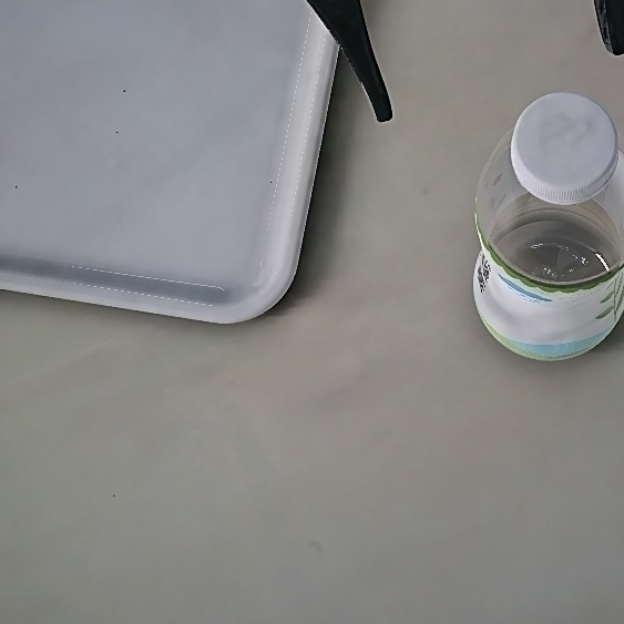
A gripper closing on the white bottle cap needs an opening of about 4.0 centimeters.
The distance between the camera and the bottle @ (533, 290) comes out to 100.9 centimeters.
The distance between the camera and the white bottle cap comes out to 93.3 centimeters.
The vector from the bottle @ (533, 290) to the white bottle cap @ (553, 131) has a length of 9.8 centimeters.
